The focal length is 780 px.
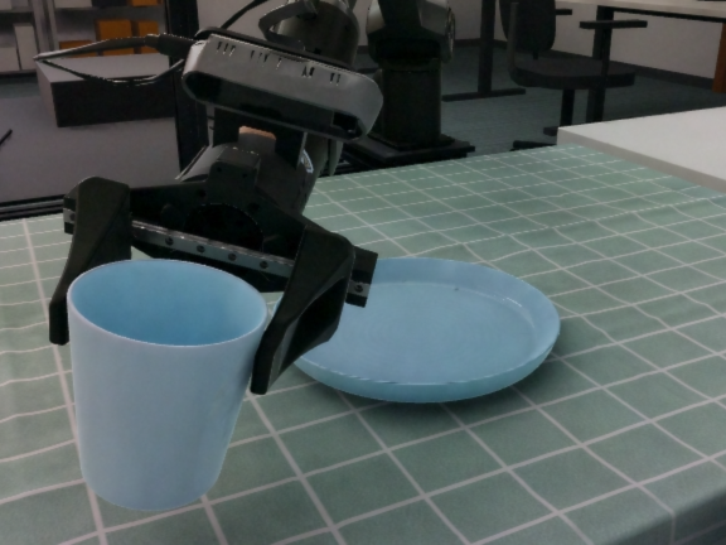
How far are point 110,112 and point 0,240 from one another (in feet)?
1.941

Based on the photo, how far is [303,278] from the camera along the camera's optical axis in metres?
0.327

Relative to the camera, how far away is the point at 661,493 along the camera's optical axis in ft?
1.193

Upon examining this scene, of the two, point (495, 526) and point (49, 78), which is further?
point (49, 78)

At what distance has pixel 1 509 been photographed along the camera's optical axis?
359 millimetres

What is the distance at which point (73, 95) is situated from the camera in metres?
1.198

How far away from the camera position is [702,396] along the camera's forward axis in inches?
17.50

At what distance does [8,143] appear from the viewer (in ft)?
3.671

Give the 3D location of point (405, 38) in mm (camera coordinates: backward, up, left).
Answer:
(-896, 267, -48)

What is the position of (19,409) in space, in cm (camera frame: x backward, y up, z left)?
(-43.8, -7.6, 19.0)

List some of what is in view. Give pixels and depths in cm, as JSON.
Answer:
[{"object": "blue cup", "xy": [161, 399], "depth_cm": 27.9}]

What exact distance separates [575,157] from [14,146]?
2.482 feet

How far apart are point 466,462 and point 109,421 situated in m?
0.182

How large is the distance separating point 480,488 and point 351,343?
0.499 feet

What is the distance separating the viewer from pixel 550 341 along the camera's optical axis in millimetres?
469

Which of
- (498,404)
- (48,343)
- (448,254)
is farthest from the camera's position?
(448,254)

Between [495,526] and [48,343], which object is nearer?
[495,526]

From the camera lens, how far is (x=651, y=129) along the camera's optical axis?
1.059m
